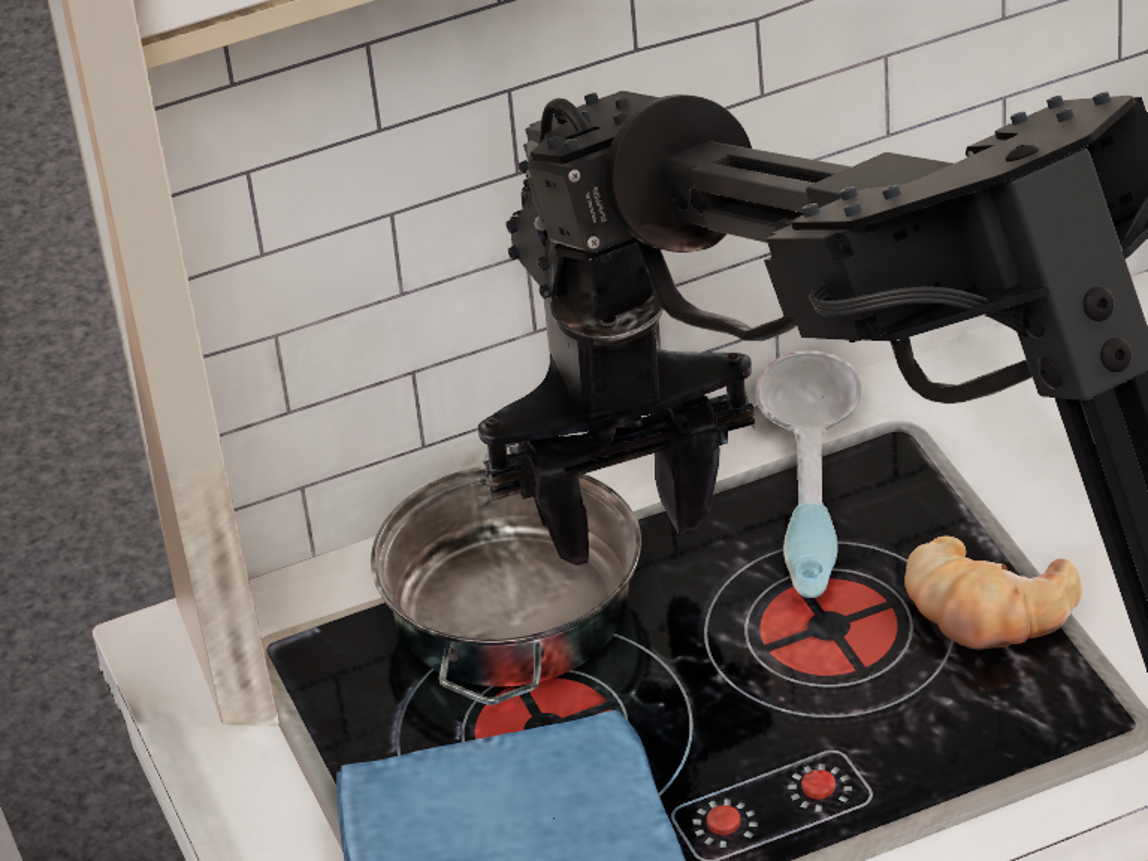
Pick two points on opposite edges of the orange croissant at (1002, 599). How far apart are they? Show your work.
Real size ≈ 6.1 cm
Opposite edges: (904, 581), (1070, 613)
Size in the image = sqrt((1070 - 904)^2 + (613 - 581)^2) = 169 px
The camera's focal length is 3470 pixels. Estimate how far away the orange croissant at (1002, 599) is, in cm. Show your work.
Depth = focal length * real size / size in the image = 3470 * 6.1 / 169 = 125.2 cm
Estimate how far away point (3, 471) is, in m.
2.361
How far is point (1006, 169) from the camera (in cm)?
88.9
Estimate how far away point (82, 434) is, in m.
2.384
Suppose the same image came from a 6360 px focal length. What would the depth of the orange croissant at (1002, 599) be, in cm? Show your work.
Depth = focal length * real size / size in the image = 6360 * 6.1 / 169 = 229.6 cm
